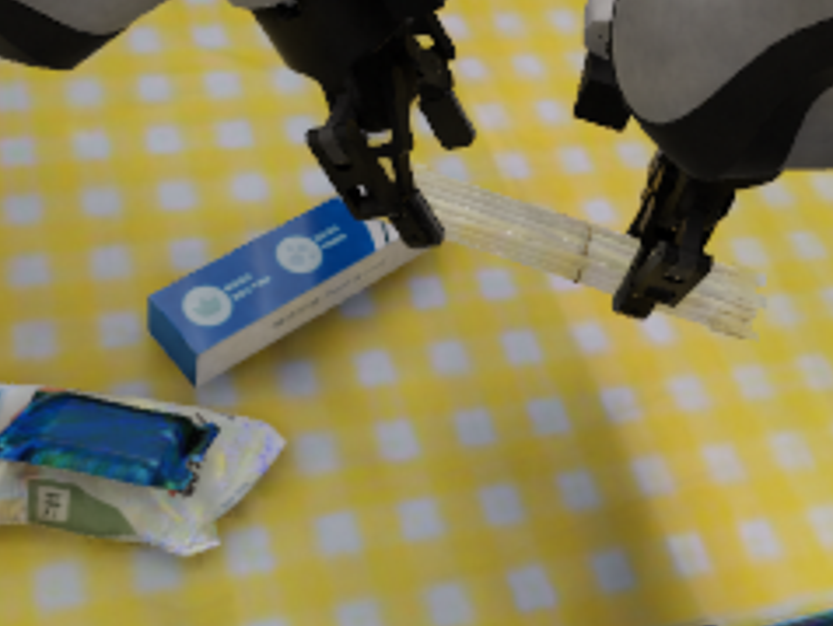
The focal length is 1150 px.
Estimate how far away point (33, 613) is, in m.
0.617
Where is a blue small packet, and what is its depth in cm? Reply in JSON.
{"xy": [155, 438], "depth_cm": 63.0}
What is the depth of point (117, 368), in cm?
71.9
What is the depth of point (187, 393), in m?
0.717
